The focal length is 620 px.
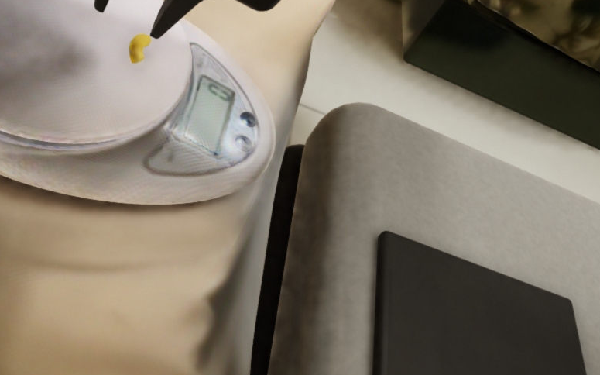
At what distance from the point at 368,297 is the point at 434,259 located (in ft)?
0.180

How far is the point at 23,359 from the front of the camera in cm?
20.9

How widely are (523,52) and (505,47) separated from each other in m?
0.027

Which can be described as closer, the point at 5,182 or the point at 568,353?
the point at 5,182

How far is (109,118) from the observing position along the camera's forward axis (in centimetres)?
23.9

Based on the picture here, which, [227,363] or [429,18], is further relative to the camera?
[429,18]

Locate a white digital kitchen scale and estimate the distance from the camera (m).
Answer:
(13, 97), 0.226 m

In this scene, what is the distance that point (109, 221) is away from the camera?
249mm

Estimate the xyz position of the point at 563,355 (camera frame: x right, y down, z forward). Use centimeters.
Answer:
(16.4, 10.4, 38.1)

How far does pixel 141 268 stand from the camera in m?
0.244

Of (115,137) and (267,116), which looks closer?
(115,137)

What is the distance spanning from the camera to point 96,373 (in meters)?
0.216

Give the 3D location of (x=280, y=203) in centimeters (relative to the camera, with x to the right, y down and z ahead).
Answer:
(-1.5, 1.2, 48.4)

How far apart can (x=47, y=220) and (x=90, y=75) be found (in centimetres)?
5.8

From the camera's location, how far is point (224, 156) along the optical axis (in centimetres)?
26.6

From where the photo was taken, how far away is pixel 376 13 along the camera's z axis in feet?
2.883

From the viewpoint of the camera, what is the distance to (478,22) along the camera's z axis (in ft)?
2.513

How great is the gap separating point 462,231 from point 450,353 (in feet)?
0.321
